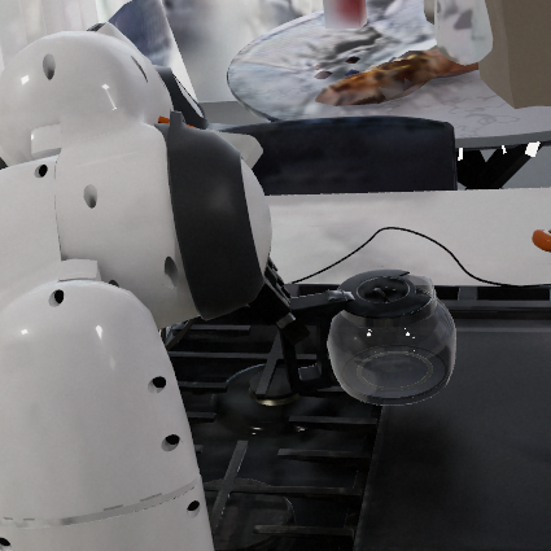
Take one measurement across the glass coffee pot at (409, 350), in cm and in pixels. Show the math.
Physical size ≈ 16.5 cm
Edges: (280, 337), (456, 337)
Size in pixels = 456 − 280 = 176 px
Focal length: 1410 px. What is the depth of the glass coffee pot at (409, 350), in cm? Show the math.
Depth = focal length × physical size / size in pixels = 1410 × 16.5 / 176 = 132.2 cm
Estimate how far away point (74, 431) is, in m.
0.67
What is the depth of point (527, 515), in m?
1.21
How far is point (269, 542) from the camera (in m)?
1.27
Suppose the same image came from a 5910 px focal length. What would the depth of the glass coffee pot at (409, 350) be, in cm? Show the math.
Depth = focal length × physical size / size in pixels = 5910 × 16.5 / 176 = 554.1 cm
